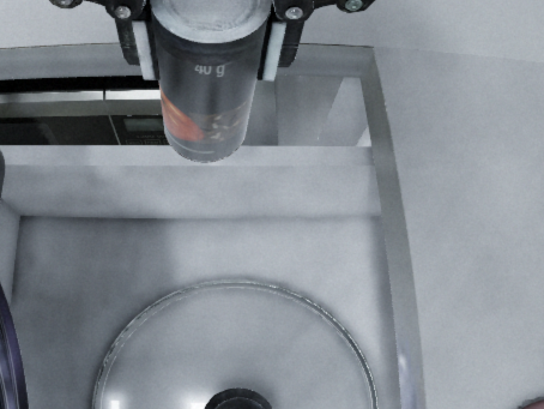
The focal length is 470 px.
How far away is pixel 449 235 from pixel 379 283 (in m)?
0.192

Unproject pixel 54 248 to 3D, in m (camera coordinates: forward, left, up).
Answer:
(0.414, 0.204, -0.045)

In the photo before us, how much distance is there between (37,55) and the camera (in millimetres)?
278

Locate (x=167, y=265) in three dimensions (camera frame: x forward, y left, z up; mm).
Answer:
(423, 95, -57)

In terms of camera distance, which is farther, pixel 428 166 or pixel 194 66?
pixel 428 166

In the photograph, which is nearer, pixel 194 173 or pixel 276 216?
pixel 194 173

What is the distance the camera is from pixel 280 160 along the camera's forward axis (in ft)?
1.114

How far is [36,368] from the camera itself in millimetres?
375

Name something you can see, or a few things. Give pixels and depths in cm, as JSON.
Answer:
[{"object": "small black container", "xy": [213, 104], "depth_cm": 17.1}]

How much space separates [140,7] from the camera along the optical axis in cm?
13.2

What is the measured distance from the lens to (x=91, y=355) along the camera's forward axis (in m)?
0.387

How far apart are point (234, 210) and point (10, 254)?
21.6cm

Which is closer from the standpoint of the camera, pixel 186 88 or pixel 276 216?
pixel 186 88

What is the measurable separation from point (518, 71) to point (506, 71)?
12mm

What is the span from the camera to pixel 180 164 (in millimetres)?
329

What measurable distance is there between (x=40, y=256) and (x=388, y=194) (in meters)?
0.321

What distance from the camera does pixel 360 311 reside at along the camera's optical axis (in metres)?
0.429

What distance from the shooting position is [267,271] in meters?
0.433
